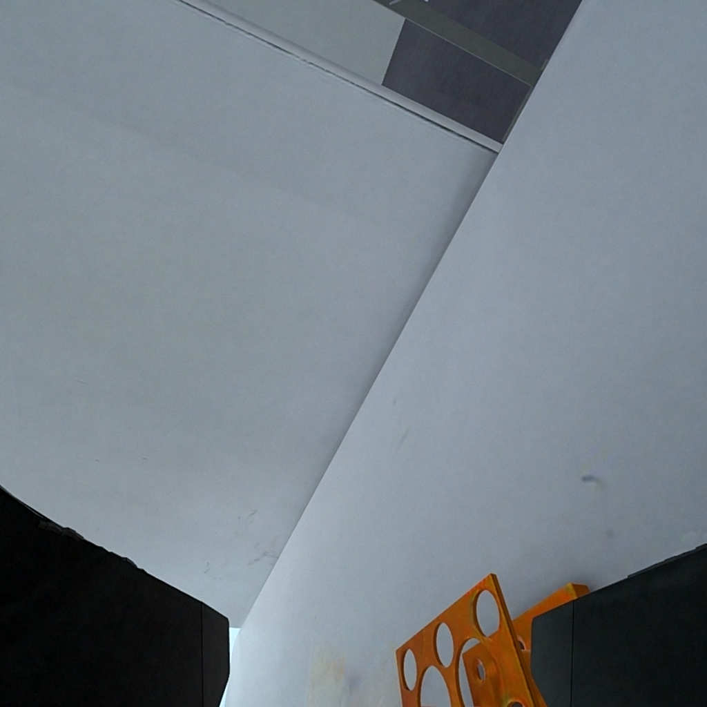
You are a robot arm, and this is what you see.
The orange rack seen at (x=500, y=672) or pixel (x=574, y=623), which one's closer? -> pixel (x=574, y=623)
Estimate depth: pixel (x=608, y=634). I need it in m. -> 0.056
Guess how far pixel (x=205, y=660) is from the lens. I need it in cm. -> 6.5
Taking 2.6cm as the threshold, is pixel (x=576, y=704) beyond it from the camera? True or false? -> True
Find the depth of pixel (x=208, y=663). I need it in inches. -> 2.6
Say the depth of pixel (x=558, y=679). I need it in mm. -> 68
